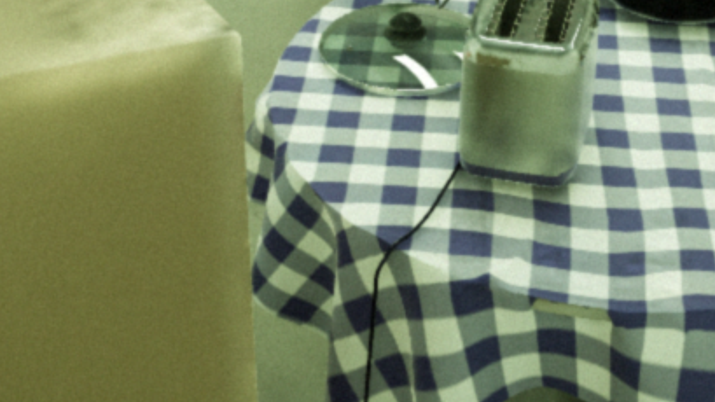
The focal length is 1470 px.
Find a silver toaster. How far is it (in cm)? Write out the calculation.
Pixel: (521, 41)
Edge pixels: (461, 73), (594, 85)
Size in pixels = √((594 - 461)² + (85 - 73)²) = 134 px
Physical size ≈ 17.2 cm
Depth = focal length · physical size / size in pixels = 1470 · 17.2 / 134 = 188.7 cm
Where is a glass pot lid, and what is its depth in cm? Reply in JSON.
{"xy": [401, 51], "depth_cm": 204.3}
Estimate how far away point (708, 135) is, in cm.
188.8
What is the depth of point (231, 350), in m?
1.194
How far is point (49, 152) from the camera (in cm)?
105.9
